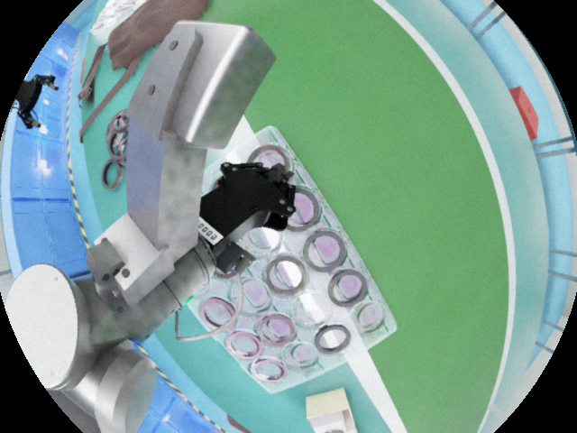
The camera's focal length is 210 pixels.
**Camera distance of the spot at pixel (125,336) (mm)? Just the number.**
73

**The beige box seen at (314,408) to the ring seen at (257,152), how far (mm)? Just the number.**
434

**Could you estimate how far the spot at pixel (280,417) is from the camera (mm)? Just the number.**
290

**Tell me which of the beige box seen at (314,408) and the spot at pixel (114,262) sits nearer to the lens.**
spot at pixel (114,262)

